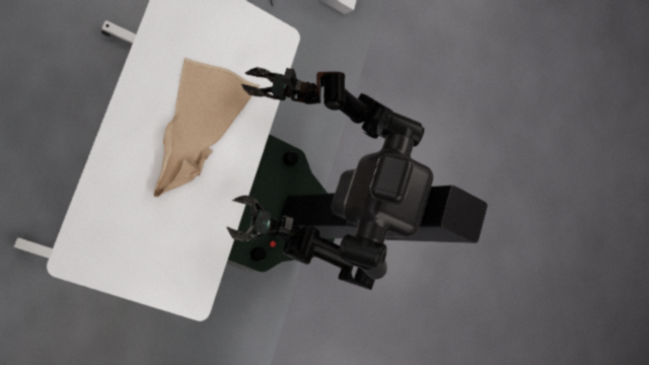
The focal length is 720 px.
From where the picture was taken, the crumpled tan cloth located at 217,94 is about 2.66 m away.
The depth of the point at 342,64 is 3.91 m.
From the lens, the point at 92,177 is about 2.41 m away.
